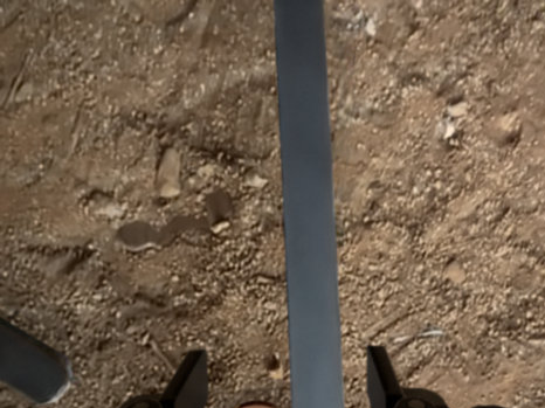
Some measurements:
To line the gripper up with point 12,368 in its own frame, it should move 20.0 cm to the left and 5.7 cm down.
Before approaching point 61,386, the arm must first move 16.8 cm to the left and 7.2 cm down.
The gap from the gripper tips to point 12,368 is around 22.9 cm.
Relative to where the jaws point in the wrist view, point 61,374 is 6.4 cm down.
